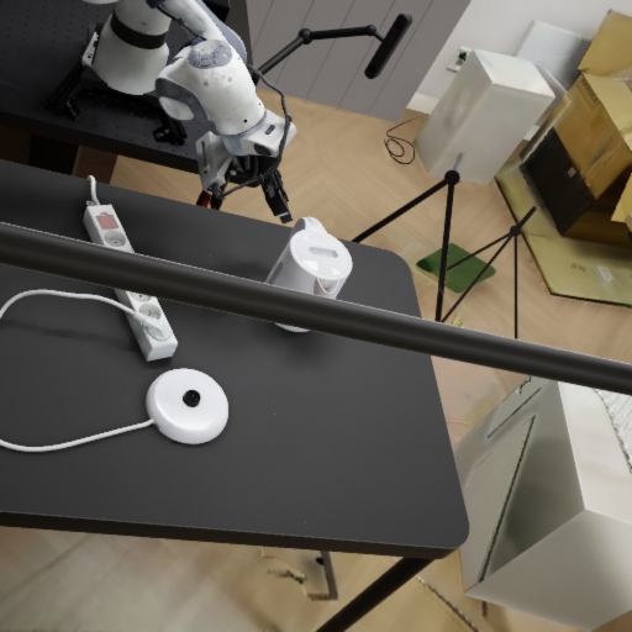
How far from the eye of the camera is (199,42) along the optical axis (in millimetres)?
1327

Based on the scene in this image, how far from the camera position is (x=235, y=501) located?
1.262 m

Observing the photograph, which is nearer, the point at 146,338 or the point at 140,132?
the point at 146,338

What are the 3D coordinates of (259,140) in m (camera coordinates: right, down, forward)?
(-0.091, -0.286, 1.315)

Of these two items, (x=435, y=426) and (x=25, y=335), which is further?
(x=435, y=426)

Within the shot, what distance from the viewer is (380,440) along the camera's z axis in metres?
1.457

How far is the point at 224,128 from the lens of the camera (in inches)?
51.92

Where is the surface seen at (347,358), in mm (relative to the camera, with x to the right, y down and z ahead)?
(60, 82, 1549)

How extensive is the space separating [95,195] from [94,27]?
48.9cm

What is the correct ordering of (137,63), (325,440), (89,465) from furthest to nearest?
(137,63)
(325,440)
(89,465)

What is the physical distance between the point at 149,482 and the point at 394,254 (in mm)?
817

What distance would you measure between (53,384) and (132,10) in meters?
0.766

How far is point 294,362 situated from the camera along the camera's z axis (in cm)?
148.9

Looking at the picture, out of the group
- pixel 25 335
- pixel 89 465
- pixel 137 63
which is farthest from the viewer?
pixel 137 63

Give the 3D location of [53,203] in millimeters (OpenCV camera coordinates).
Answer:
(-484, -208, 1492)

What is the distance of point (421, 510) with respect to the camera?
139.7 centimetres

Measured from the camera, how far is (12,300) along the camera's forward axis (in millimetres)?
1276

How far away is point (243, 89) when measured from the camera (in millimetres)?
1271

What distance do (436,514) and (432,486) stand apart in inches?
2.07

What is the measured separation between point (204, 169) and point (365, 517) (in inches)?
25.22

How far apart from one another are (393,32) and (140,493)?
1222 mm

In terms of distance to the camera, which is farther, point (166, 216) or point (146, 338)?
point (166, 216)

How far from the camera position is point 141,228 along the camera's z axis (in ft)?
5.054
